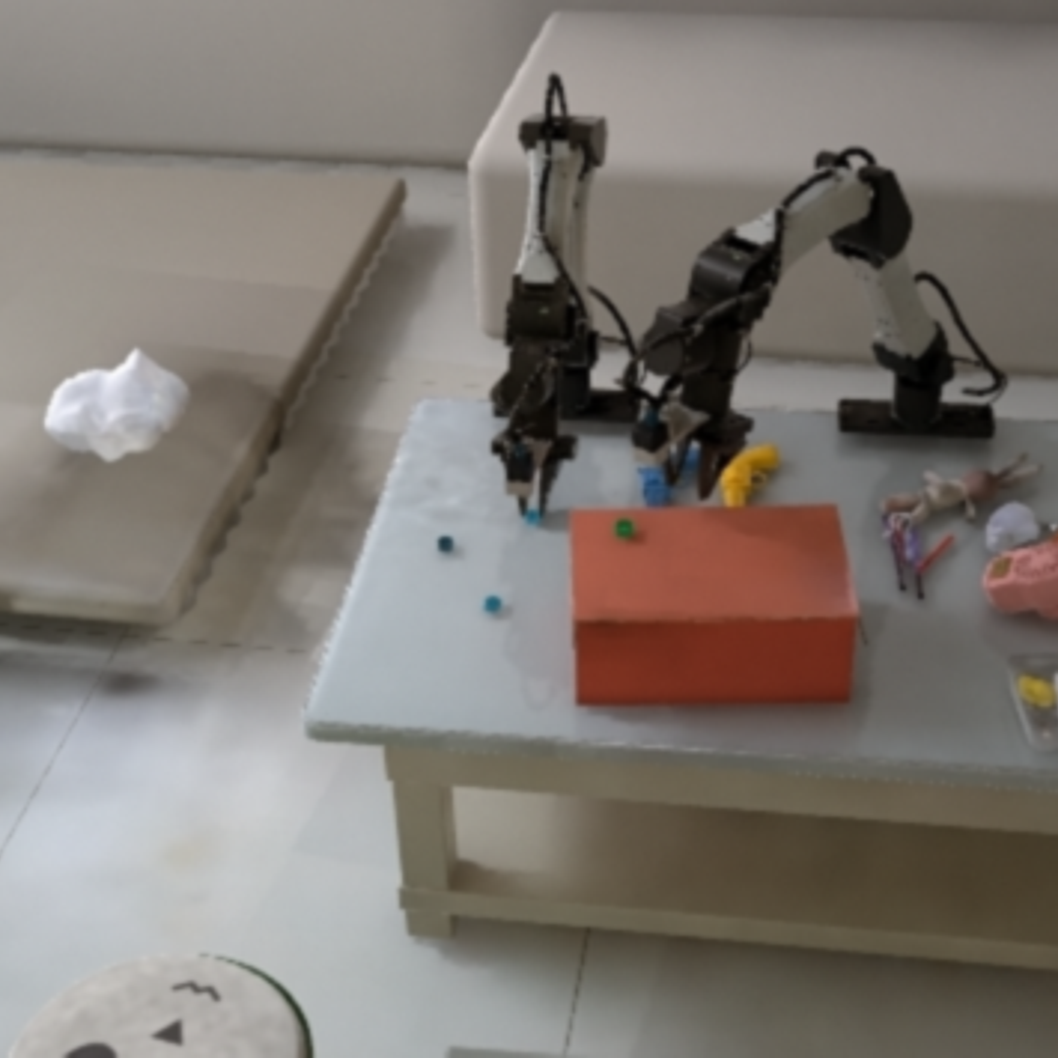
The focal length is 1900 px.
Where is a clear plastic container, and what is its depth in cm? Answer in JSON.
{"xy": [1041, 740], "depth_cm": 196.8}
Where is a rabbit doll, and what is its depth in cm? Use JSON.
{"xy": [934, 499], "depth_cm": 233.6}
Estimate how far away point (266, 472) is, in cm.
317.4
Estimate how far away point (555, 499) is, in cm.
242.3
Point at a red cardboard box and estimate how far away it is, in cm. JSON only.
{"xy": [785, 630], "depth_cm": 201.0}
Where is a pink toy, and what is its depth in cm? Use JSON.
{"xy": [1050, 570], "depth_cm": 211.1}
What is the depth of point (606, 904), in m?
2.270
